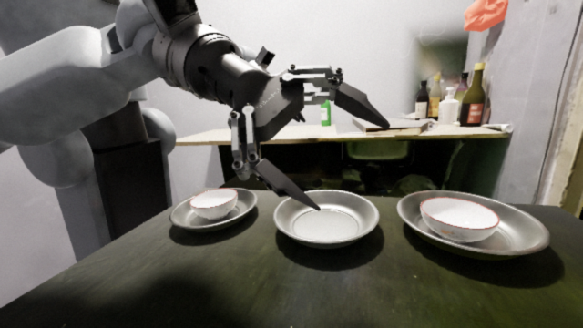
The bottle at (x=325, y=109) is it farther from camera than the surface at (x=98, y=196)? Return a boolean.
true
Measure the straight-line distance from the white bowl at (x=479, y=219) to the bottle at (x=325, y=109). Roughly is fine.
47 inches
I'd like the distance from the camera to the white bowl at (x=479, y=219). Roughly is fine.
12 inches
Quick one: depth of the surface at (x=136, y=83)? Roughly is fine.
11 inches
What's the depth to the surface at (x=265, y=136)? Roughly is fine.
8 inches
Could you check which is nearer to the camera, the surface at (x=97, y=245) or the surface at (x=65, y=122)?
the surface at (x=65, y=122)
